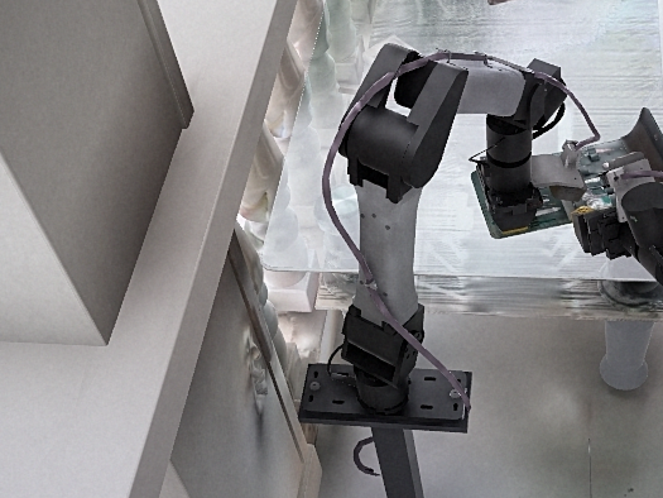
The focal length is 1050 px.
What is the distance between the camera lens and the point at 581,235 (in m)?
1.391

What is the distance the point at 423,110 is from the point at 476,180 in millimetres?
506

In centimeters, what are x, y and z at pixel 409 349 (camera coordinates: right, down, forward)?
(9.0, 11.5, 120.7)

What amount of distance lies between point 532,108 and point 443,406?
372 mm

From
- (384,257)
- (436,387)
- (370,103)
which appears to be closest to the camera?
(370,103)

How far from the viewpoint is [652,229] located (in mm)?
1231

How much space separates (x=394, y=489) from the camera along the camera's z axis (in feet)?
4.799

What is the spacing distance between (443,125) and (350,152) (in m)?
0.097

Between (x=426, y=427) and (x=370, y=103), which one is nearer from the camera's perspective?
(x=370, y=103)

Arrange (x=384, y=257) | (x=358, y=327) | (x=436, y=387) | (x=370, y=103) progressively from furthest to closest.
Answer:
(x=436, y=387), (x=358, y=327), (x=384, y=257), (x=370, y=103)

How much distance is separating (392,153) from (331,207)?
0.104m

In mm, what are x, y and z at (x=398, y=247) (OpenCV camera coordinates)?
(71, -2, 1117)

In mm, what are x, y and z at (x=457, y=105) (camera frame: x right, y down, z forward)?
(126, -143, 1048)

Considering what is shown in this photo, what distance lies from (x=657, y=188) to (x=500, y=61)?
24.0cm

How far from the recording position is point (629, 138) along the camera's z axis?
4.983ft

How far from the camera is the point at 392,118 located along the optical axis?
1040 millimetres

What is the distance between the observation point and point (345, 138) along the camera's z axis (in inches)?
41.57

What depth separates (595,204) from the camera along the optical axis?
1437mm

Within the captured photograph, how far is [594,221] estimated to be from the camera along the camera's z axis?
1359 millimetres

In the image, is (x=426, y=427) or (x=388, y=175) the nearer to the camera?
(x=388, y=175)

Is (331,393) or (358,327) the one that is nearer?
(358,327)

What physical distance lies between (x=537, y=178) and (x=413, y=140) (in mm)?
379

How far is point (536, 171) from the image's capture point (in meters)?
1.357
